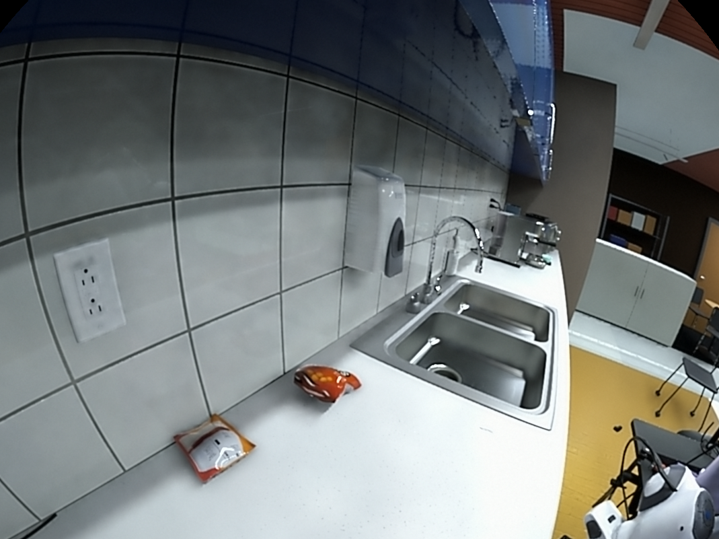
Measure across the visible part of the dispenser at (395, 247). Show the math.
Physical size ≈ 14.0 cm
Endpoints: (393, 276), (399, 217)
Apparent size = √((399 − 393)² + (276 − 217)²) = 59 px
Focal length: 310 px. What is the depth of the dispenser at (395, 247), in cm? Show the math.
Depth = focal length × physical size / apparent size = 310 × 14.0 / 59 = 73.6 cm
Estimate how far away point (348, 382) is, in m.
0.623
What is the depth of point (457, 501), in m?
0.411
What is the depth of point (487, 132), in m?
0.818
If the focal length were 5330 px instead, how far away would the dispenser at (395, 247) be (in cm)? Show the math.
Depth = focal length × physical size / apparent size = 5330 × 14.0 / 59 = 1264.7 cm
